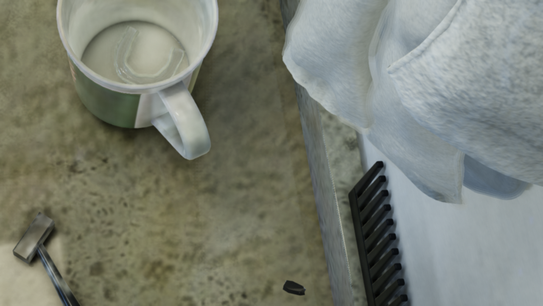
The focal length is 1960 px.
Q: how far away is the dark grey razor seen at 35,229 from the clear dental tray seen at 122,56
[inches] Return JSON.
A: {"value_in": 4.8}
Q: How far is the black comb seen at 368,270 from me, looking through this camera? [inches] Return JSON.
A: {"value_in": 43.4}
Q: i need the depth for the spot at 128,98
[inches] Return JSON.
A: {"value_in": 44.7}
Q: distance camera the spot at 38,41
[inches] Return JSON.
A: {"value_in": 48.1}
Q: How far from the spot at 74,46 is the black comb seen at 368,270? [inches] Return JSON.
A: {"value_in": 9.0}
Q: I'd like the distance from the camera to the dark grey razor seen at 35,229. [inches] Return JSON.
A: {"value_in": 46.2}
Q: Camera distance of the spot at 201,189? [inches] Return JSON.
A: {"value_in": 47.3}
